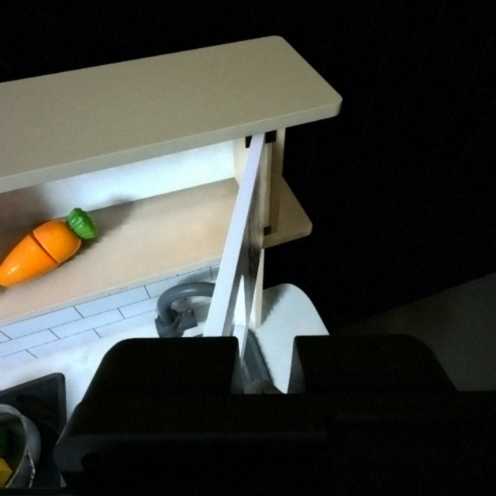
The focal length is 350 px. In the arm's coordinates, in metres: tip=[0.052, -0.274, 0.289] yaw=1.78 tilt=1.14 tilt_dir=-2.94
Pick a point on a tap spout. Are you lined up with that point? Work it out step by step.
Tap spout: at (168, 312)
Going straight down, the gripper lands at: (257, 468)
Error right in the picture ≈ -0.125 m
Error up in the picture ≈ 0.185 m
Picture right, in the arm's axes = (cos(yaw), sin(yaw)) = (cos(1.78), sin(1.78)) = (-0.208, 0.978)
Picture up, in the arm's axes = (-sin(yaw), cos(yaw)) = (-0.978, -0.208)
Move = error right * picture right + error up * picture up = -0.125 * (-0.208, 0.978) + 0.185 * (-0.978, -0.208) = (-0.155, -0.161) m
New position = tip + move = (0.052, -0.274) + (-0.155, -0.161) = (-0.103, -0.435) m
Distance to move = sqrt((-0.155)^2 + (-0.161)^2) = 0.223 m
Lined up (within 0.02 m)? 0.223 >= 0.02, so no
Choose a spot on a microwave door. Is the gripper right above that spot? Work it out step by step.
Microwave door: at (249, 216)
Going straight down, the gripper lands at: (257, 468)
Error right in the picture ≈ -0.004 m
Error up in the picture ≈ 0.095 m
Picture right, in the arm's axes = (cos(yaw), sin(yaw)) = (cos(1.78), sin(1.78)) = (-0.208, 0.978)
Picture up, in the arm's axes = (-sin(yaw), cos(yaw)) = (-0.978, -0.208)
Move = error right * picture right + error up * picture up = -0.004 * (-0.208, 0.978) + 0.095 * (-0.978, -0.208) = (-0.092, -0.024) m
New position = tip + move = (0.052, -0.274) + (-0.092, -0.024) = (-0.040, -0.298) m
Distance to move = sqrt((-0.092)^2 + (-0.024)^2) = 0.095 m
Lined up (within 0.02 m)? 0.095 >= 0.02, so no
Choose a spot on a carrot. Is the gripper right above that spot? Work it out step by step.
Carrot: at (29, 266)
Going straight down, the gripper lands at: (257, 468)
Error right in the picture ≈ -0.197 m
Error up in the picture ≈ 0.127 m
Picture right, in the arm's axes = (cos(yaw), sin(yaw)) = (cos(1.78), sin(1.78)) = (-0.208, 0.978)
Picture up, in the arm's axes = (-sin(yaw), cos(yaw)) = (-0.978, -0.208)
Move = error right * picture right + error up * picture up = -0.197 * (-0.208, 0.978) + 0.127 * (-0.978, -0.208) = (-0.083, -0.219) m
New position = tip + move = (0.052, -0.274) + (-0.083, -0.219) = (-0.031, -0.493) m
Distance to move = sqrt((-0.083)^2 + (-0.219)^2) = 0.234 m
Lined up (within 0.02 m)? 0.234 >= 0.02, so no
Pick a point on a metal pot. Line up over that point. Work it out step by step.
Metal pot: at (25, 442)
Going straight down, the gripper lands at: (257, 468)
Error right in the picture ≈ -0.284 m
Error up in the picture ≈ 0.024 m
Picture right, in the arm's axes = (cos(yaw), sin(yaw)) = (cos(1.78), sin(1.78)) = (-0.208, 0.978)
Picture up, in the arm's axes = (-sin(yaw), cos(yaw)) = (-0.978, -0.208)
Move = error right * picture right + error up * picture up = -0.284 * (-0.208, 0.978) + 0.024 * (-0.978, -0.208) = (0.036, -0.283) m
New position = tip + move = (0.052, -0.274) + (0.036, -0.283) = (0.088, -0.557) m
Distance to move = sqrt(0.036^2 + (-0.283)^2) = 0.285 m
Lined up to begin with (within 0.02 m)? 0.285 >= 0.02, so no
